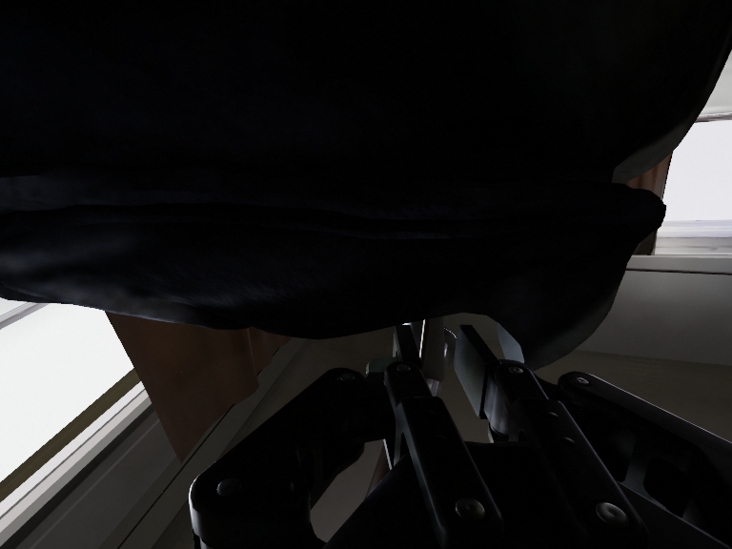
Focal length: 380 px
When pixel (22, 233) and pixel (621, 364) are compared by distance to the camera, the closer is pixel (22, 233).
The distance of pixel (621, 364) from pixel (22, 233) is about 2100 mm.
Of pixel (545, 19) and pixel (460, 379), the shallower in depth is pixel (545, 19).
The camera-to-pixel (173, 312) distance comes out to 99 mm.
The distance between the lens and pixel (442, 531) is 66 mm.
